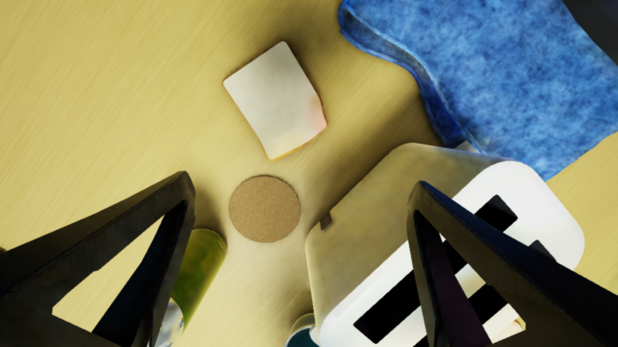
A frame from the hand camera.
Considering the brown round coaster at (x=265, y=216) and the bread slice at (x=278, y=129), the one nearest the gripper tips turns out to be the bread slice.
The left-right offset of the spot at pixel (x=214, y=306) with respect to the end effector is 0.143 metres to the left.
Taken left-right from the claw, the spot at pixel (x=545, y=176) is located 0.325 metres to the right.
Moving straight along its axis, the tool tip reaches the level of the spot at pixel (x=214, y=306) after 0.054 metres.
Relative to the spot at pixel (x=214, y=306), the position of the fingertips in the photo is higher.
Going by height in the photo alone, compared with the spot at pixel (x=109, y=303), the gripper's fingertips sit higher.
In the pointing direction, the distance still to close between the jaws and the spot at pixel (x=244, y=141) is 0.195 metres.
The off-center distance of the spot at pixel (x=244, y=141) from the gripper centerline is 0.088 metres to the left.
